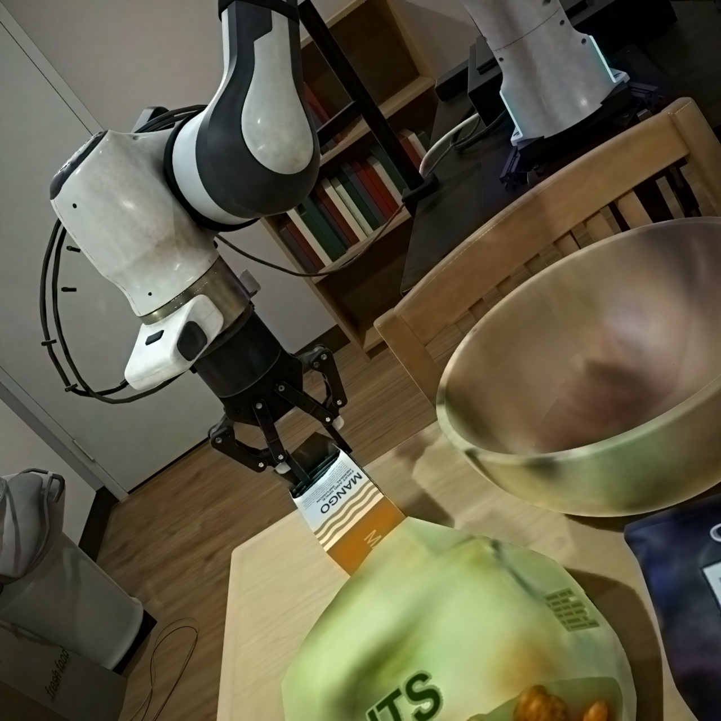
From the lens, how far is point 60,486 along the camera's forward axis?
2.175 meters

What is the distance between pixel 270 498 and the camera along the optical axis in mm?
2604

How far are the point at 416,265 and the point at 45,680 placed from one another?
1577 millimetres

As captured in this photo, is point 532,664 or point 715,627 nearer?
point 715,627

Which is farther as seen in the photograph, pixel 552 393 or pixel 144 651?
pixel 144 651

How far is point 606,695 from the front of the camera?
0.429 meters

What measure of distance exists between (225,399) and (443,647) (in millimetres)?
325

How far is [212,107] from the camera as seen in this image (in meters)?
0.575

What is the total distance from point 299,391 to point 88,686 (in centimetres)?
179.0

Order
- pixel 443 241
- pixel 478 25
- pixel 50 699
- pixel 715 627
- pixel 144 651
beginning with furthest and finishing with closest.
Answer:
pixel 144 651 → pixel 50 699 → pixel 443 241 → pixel 478 25 → pixel 715 627

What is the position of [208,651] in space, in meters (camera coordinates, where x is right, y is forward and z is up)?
(-0.424, 2.126, -0.812)

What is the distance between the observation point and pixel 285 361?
692 millimetres

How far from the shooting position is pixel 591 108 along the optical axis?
1073 millimetres

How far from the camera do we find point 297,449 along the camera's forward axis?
754 mm

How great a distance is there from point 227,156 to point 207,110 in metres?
0.053

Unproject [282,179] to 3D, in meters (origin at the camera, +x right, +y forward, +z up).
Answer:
(-0.059, 0.580, 0.138)

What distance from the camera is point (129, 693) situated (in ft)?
7.194

